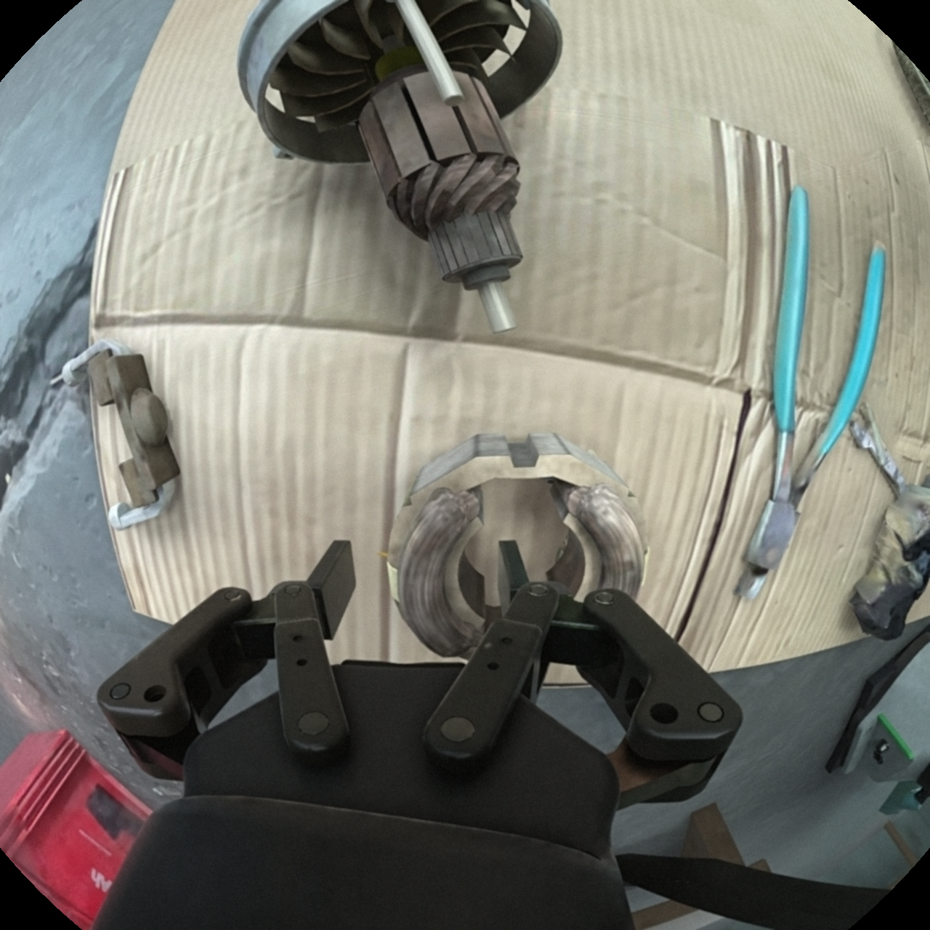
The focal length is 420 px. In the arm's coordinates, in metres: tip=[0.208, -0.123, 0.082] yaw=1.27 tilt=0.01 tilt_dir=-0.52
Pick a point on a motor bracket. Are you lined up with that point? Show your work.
Motor bracket: pixel (145, 425)
Going straight down, the gripper lands at: (428, 545)
Offset right in the picture ≈ -0.132 m
Offset up in the picture ≈ 0.058 m
Picture right, in the arm's axes = (cos(yaw), sin(yaw)) = (cos(1.27), sin(1.27)) = (0.296, 0.955)
Picture up, in the arm's axes = (-sin(yaw), cos(yaw)) = (-0.955, 0.296)
Move = offset right × picture right + offset up × picture up = -0.132 × (0.296, 0.955) + 0.058 × (-0.955, 0.296) = (-0.094, -0.109) m
Target = tip + move = (0.208, -0.123) + (-0.094, -0.109) = (0.114, -0.232) m
Distance to move = √((-0.094)² + (-0.109)²) = 0.144 m
Lined up (within 0.02 m)? 0.144 ≥ 0.02, so no
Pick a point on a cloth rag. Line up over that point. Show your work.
Cloth rag: pixel (899, 530)
Going straight down, the gripper lands at: (428, 545)
Offset right in the picture ≈ 0.324 m
Offset up in the picture ≈ -0.017 m (as if seen from straight overhead; perspective puts the point's pixel above the landing spot)
Picture right, in the arm's axes = (cos(yaw), sin(yaw)) = (cos(1.27), sin(1.27)) = (0.296, 0.955)
Picture up, in the arm's axes = (-sin(yaw), cos(yaw)) = (-0.955, 0.296)
Move = offset right × picture right + offset up × picture up = 0.324 × (0.296, 0.955) + (-0.017) × (-0.955, 0.296) = (0.112, 0.304) m
Target = tip + move = (0.208, -0.123) + (0.112, 0.304) = (0.320, 0.181) m
Distance to move = √(0.112² + 0.304²) = 0.324 m
Already lined up (within 0.02 m)? 0.324 ≥ 0.02, so no
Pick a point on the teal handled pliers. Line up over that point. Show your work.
Teal handled pliers: pixel (773, 543)
Going straight down, the gripper lands at: (428, 545)
Offset right in the picture ≈ 0.190 m
Offset up in the picture ≈ -0.016 m
Picture right, in the arm's axes = (cos(yaw), sin(yaw)) = (cos(1.27), sin(1.27)) = (0.296, 0.955)
Picture up, in the arm's axes = (-sin(yaw), cos(yaw)) = (-0.955, 0.296)
Move = offset right × picture right + offset up × picture up = 0.190 × (0.296, 0.955) + (-0.016) × (-0.955, 0.296) = (0.072, 0.177) m
Target = tip + move = (0.208, -0.123) + (0.072, 0.177) = (0.280, 0.054) m
Distance to move = √(0.072² + 0.177²) = 0.191 m
Already lined up (within 0.02 m)? 0.191 ≥ 0.02, so no
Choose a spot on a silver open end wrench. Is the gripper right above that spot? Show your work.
Silver open end wrench: pixel (890, 468)
Going straight down, the gripper lands at: (428, 545)
Offset right in the picture ≈ 0.316 m
Offset up in the picture ≈ 0.024 m
Picture right, in the arm's axes = (cos(yaw), sin(yaw)) = (cos(1.27), sin(1.27)) = (0.296, 0.955)
Picture up, in the arm's axes = (-sin(yaw), cos(yaw)) = (-0.955, 0.296)
Move = offset right × picture right + offset up × picture up = 0.316 × (0.296, 0.955) + 0.024 × (-0.955, 0.296) = (0.071, 0.309) m
Target = tip + move = (0.208, -0.123) + (0.071, 0.309) = (0.279, 0.186) m
Distance to move = √(0.071² + 0.309²) = 0.317 m
Lined up (within 0.02 m)? 0.317 ≥ 0.02, so no
